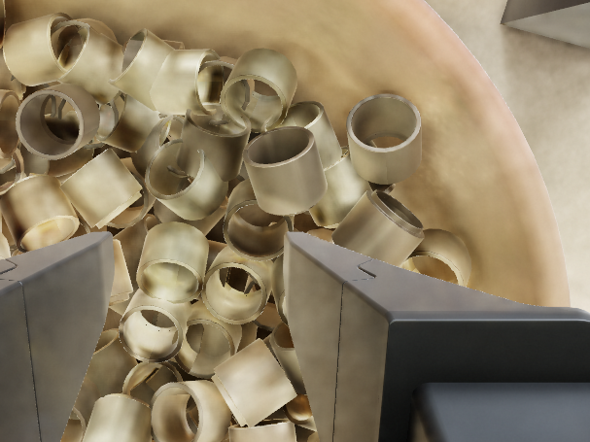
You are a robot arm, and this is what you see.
How much approach distance remains between the fingertips and the small sleeve at (x=274, y=175)?
(A) 92 millimeters
(B) 166 millimeters
Answer:
A
In the approach direction, what's the distance between the fingertips and pixel (x=271, y=94)?
(A) 304 millimeters
(B) 557 millimeters
(C) 166 millimeters
Answer:
C
Give the horizontal offset in the image from the fingertips to the small sleeve at (x=274, y=175).
(A) right 22 millimeters
(B) left 22 millimeters
Answer:
A
Tell me the sideways offset of pixel (x=271, y=94) relative to the end effector.
(A) left 24 millimeters
(B) right 24 millimeters
Answer:
B
